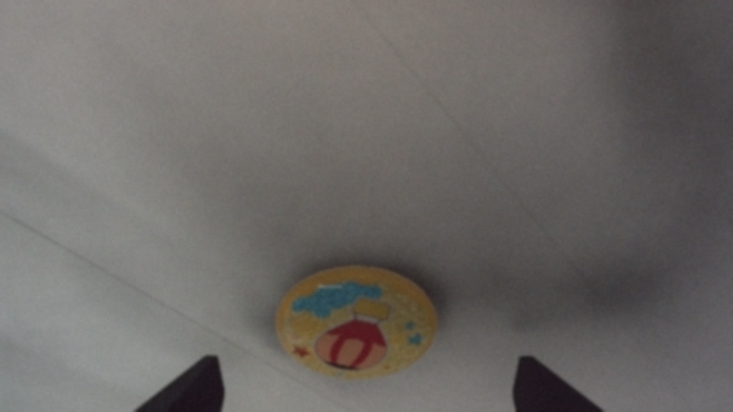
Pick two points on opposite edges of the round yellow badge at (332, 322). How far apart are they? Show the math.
Physical span ≈ 4.2 cm
Opposite edges: (276, 322), (436, 322)
Apparent span = 436 - 276 = 160 px
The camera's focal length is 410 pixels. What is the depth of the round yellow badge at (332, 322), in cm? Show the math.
Depth = focal length × physical span / apparent span = 410 × 4.2 / 160 = 10.8 cm
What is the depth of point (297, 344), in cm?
11.1
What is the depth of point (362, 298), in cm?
10.1
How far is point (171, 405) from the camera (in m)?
0.077
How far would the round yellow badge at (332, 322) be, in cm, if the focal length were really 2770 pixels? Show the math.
Depth = focal length × physical span / apparent span = 2770 × 4.2 / 160 = 72.7 cm
